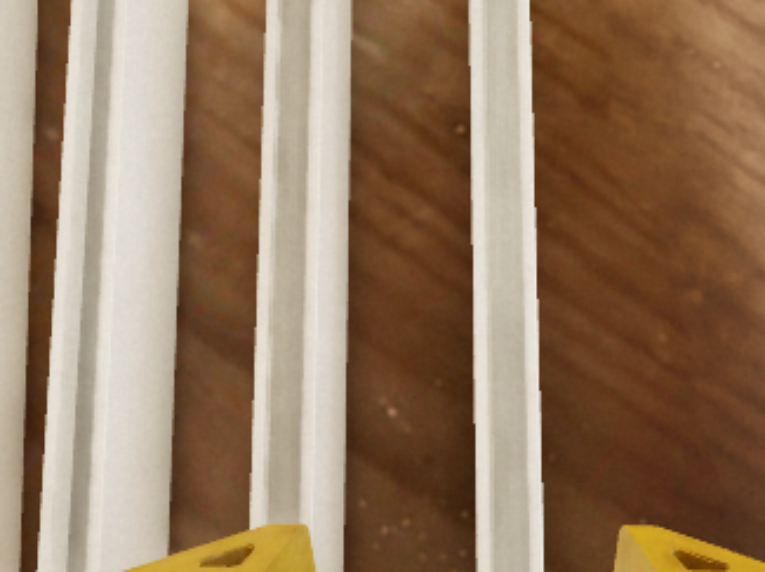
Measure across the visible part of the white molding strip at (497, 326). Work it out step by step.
Physical size: about 1.8 cm
Edges: (473, 327), (536, 326)
Size in the image = sqrt((536 - 473)^2 + (327 - 326)^2) = 63 px
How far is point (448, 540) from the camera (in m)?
0.215
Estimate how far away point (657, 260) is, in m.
0.224
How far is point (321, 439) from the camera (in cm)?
18.8
